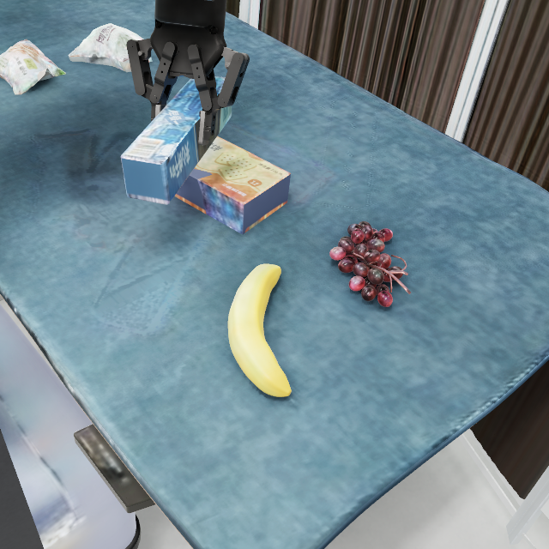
[request] Which object, point <457, 159> or the dark red grapes at pixel <356, 231>, has more distance to the camera?
[reply] Point <457, 159>.
[request] Which object, the yellow banana at pixel <258, 284> or the snack bag at pixel <27, 62>, has more distance to the camera?
[reply] The snack bag.
[request] Which object, point <207, 471> or point <293, 295>, has more distance to the camera?
[reply] Point <293, 295>.
